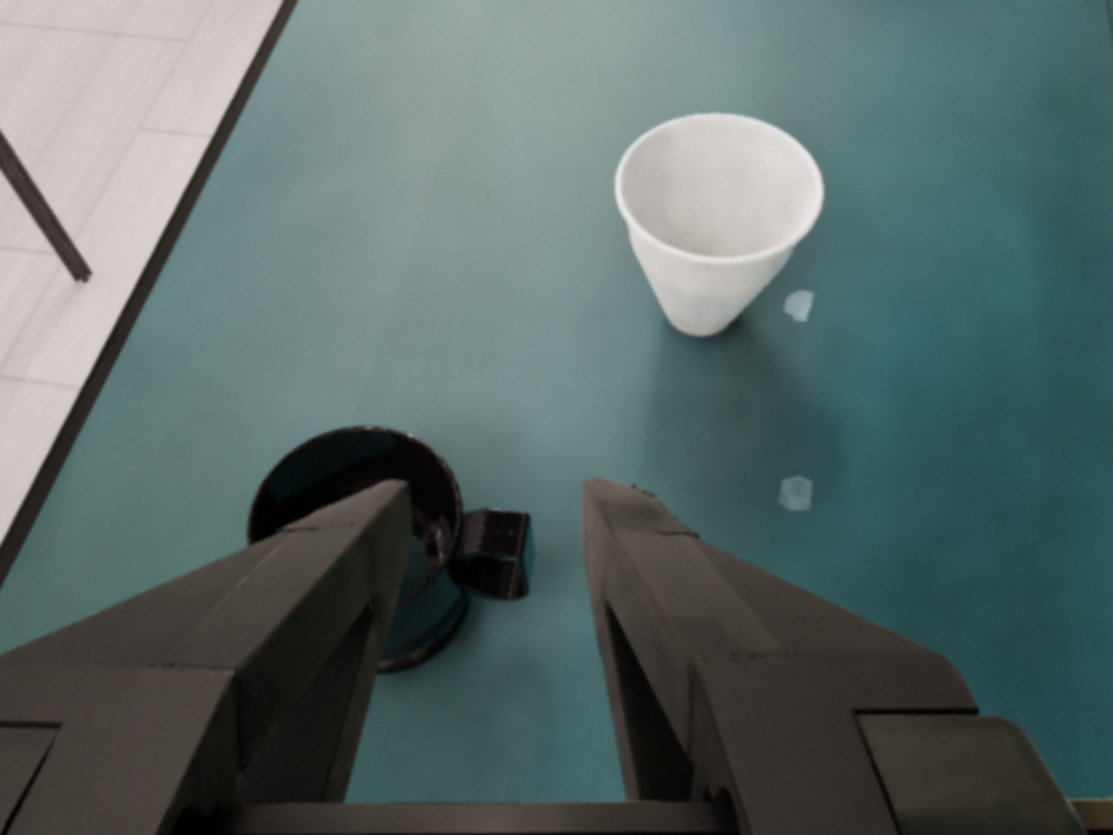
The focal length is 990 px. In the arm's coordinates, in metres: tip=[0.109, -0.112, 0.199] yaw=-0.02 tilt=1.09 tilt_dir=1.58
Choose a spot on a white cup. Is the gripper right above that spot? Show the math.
White cup: at (725, 197)
Where the gripper would land: (544, 791)
Error right in the image ≈ 0.085 m
Error up in the image ≈ 0.241 m
Image right, in the arm's axes = (cos(yaw), sin(yaw)) = (cos(-0.02), sin(-0.02)) = (1.000, -0.020)
Image up, in the arm's axes = (-sin(yaw), cos(yaw)) = (0.020, 1.000)
Move = error right × image right + error up × image up = 0.085 × (1.000, -0.020) + 0.241 × (0.020, 1.000) = (0.090, 0.239) m
Target = tip + move = (0.109, -0.112) + (0.090, 0.239) = (0.199, 0.127) m
Distance to move = √(0.090² + 0.239²) = 0.255 m
Lined up (within 0.02 m)? 0.255 ≥ 0.02, so no
